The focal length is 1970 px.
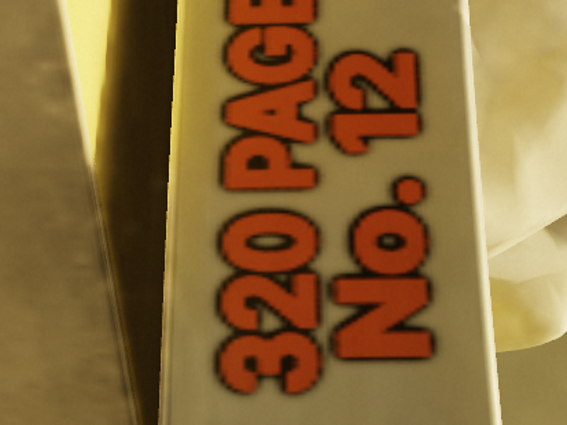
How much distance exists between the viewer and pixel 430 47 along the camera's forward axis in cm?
18.6

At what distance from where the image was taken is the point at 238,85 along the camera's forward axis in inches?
7.24

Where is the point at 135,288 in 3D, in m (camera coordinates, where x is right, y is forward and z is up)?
(-0.016, 0.212, -0.008)

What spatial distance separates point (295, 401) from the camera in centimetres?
16.3

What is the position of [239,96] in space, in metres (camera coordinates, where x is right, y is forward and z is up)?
(-0.004, 0.183, 0.011)

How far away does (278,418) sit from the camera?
162mm

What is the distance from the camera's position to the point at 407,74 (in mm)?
184

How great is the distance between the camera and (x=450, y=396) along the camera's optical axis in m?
0.16

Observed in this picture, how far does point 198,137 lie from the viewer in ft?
0.59

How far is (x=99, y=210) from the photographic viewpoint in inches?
7.29

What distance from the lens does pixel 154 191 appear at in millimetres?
230
